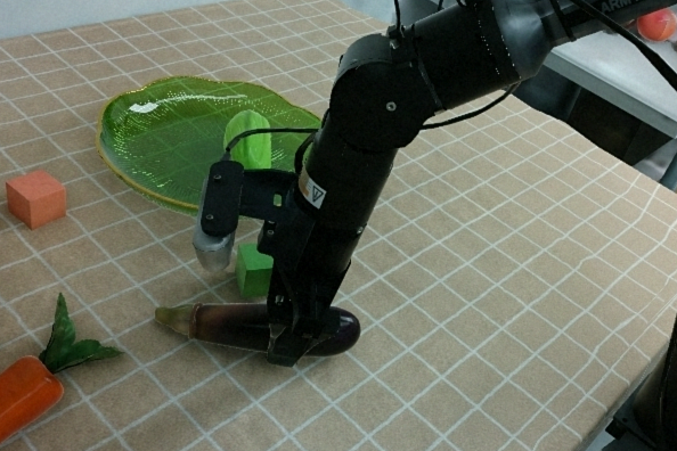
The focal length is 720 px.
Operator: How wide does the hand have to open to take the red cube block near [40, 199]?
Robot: Roughly 5.5 centimetres.
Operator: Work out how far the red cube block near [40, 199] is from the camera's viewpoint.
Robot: Roughly 62.8 centimetres.
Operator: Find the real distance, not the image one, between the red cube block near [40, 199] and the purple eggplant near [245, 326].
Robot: Roughly 22.2 centimetres.
